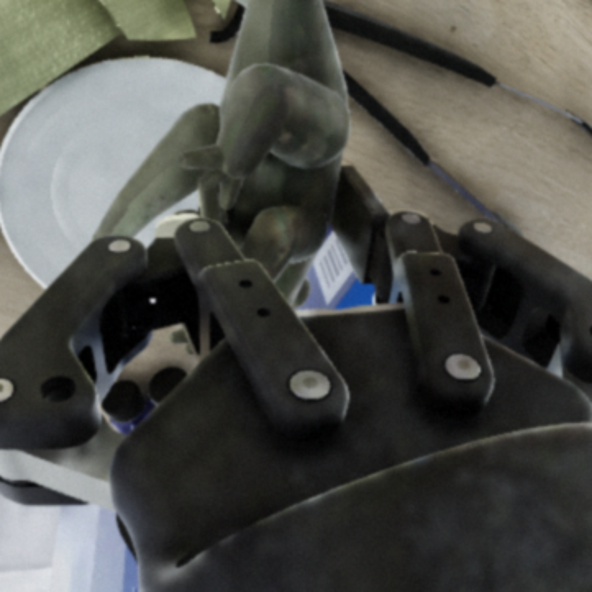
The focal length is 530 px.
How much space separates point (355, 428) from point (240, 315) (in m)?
0.027

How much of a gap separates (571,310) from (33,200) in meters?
0.265

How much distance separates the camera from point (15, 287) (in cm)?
31.1

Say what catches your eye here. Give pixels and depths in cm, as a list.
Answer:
- green cloth (27, 15): 17.5 cm

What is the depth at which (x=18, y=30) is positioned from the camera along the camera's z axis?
177 mm

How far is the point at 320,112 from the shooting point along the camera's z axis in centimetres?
12.8

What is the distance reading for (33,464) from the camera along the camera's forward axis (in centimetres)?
7.6

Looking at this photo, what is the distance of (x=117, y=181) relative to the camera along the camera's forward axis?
0.895 feet

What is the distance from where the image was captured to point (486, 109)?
0.958 feet

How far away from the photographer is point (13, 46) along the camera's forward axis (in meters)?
0.181

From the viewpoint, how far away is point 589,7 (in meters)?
0.260

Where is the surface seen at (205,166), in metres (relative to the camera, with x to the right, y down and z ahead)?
(-0.022, -0.031, 0.124)

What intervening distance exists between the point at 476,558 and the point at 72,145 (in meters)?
0.271

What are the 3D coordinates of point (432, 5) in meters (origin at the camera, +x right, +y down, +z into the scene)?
(0.078, -0.147, 0.246)

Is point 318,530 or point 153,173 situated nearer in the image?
point 318,530

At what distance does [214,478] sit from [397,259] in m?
0.065

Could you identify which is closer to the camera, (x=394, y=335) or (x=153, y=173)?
(x=394, y=335)

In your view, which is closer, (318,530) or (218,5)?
(318,530)
